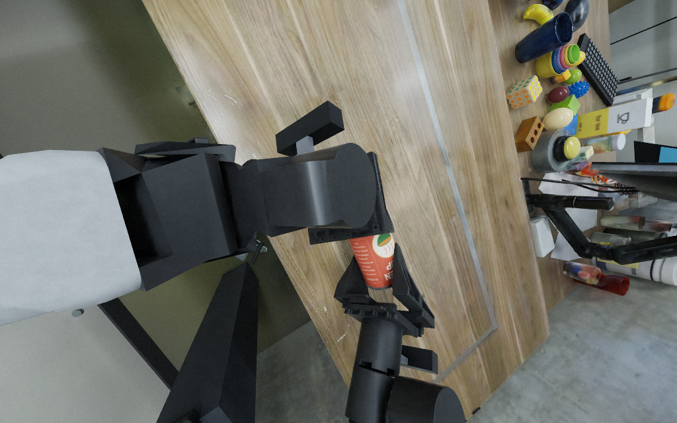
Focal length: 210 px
Operator: By how much does the camera's distance to the point at (634, 266) exceed its distance to the cream egg-shaped toy at (562, 121)?
Robot: 16.3 cm
Operator: Estimate the camera's range to the yellow push button at (561, 153).
Robot: 68.1 cm
Operator: whats closer to the camera the small jar at (616, 143) or the dark blue cup at (561, 26)
Robot: the dark blue cup
Operator: Between the point at (181, 245) and the point at (139, 28), which is further from where the shot was taken?
Robot: the point at (139, 28)
Operator: Can you tell me whether the point at (425, 408) or the point at (547, 322) is closer to the camera?
Robot: the point at (425, 408)
Operator: Give the depth of the black keyboard at (607, 88) relative to the camera.
Robot: 83.1 cm
